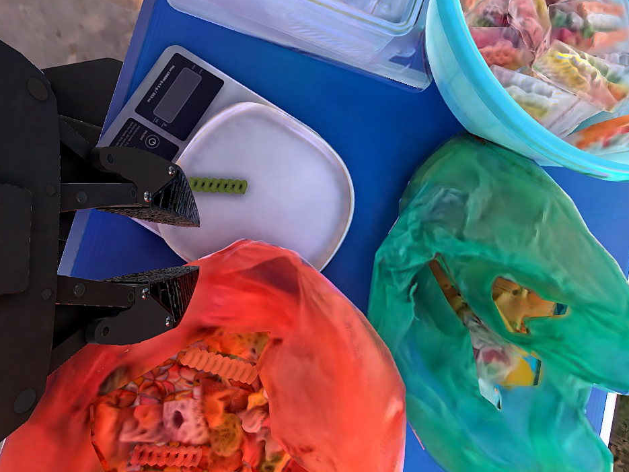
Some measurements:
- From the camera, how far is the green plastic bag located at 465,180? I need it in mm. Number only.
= 281
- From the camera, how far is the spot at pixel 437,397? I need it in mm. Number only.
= 227
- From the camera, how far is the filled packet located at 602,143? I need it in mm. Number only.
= 304
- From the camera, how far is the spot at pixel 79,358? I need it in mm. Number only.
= 208
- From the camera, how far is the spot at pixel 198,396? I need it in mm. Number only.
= 230
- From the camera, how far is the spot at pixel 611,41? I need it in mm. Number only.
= 323
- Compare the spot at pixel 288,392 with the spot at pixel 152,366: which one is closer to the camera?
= spot at pixel 288,392
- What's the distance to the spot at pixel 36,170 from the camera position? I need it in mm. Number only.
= 59
